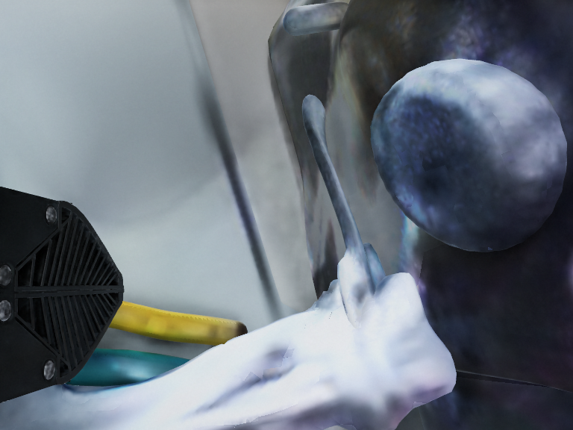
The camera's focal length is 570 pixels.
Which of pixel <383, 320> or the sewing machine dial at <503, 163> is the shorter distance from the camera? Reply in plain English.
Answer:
In the comparison between pixel <383, 320> and the sewing machine dial at <503, 163>, the closer to the camera is the sewing machine dial at <503, 163>.
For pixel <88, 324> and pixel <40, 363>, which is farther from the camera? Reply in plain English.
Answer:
As for pixel <88, 324> and pixel <40, 363>, the farther away is pixel <88, 324>.
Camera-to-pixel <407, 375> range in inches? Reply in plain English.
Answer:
From the look of it, pixel <407, 375> is 6.8 inches from the camera.
